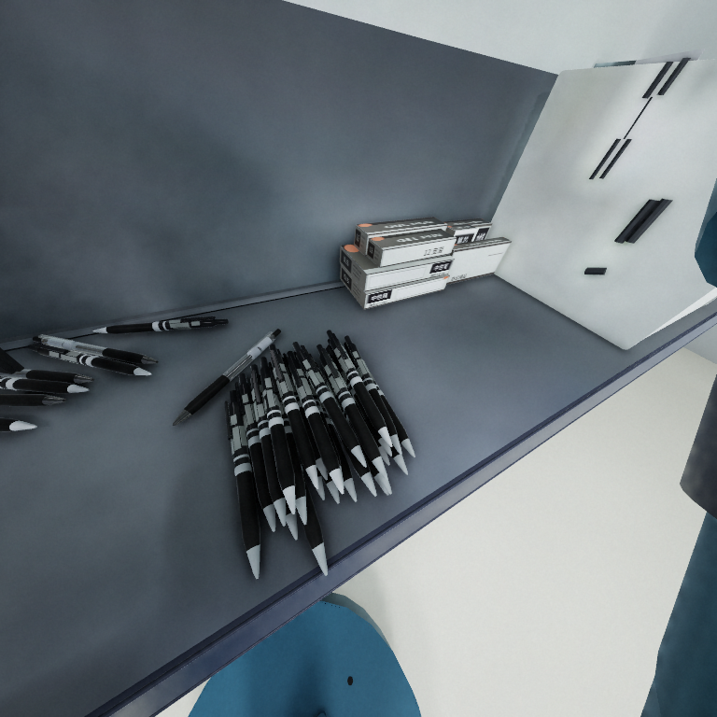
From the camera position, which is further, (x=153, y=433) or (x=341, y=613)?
(x=341, y=613)

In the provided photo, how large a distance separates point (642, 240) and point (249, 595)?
1.681 ft

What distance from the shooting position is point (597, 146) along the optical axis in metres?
0.273

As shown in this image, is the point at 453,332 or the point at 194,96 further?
the point at 453,332

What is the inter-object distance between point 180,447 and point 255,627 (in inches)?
5.20

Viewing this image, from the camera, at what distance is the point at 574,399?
0.794ft

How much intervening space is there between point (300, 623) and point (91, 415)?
29.21 inches

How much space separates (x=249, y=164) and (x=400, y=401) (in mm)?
299

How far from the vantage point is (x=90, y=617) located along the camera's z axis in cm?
12.0

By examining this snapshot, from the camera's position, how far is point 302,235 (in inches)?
12.03

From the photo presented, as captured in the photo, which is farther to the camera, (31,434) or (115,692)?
(31,434)

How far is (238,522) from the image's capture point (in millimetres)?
151

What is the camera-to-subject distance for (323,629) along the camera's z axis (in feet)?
1.842

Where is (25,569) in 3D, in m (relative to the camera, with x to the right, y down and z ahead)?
(-0.198, 0.126, 0.130)

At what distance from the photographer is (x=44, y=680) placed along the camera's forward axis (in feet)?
0.348

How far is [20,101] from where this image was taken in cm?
15.9

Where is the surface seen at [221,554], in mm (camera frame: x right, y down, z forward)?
(-88, 125, 140)
